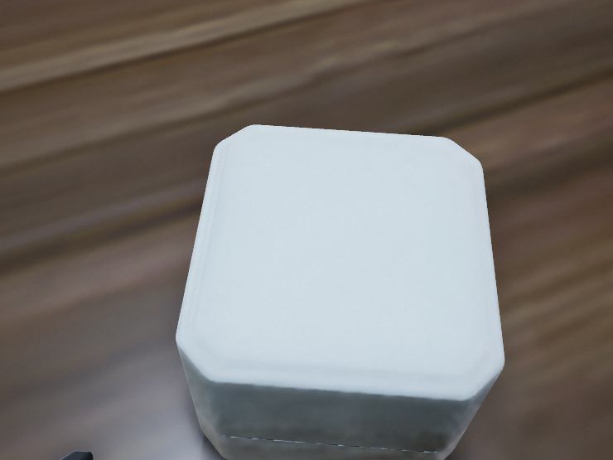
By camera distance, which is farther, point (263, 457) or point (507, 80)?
point (507, 80)

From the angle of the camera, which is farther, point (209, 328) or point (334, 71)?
point (334, 71)

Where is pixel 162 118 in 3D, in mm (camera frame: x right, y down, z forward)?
(-39, -30, 182)

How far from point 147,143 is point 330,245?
86mm

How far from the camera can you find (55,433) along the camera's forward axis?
13.0 cm

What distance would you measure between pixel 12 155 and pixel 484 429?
131 mm

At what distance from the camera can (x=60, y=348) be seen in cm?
14.1

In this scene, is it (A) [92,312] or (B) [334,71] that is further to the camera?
(B) [334,71]

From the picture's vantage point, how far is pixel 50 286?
0.150 m

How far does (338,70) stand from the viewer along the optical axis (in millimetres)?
195

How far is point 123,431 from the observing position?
0.131 metres

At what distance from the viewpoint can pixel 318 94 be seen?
18.9 cm

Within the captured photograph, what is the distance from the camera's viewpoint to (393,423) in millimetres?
105

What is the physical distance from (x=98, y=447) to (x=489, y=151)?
0.118 meters

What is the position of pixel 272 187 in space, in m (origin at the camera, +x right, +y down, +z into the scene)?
(-0.006, -0.007, 0.114)

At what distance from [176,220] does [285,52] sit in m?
0.068

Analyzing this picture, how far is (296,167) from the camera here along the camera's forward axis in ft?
0.383
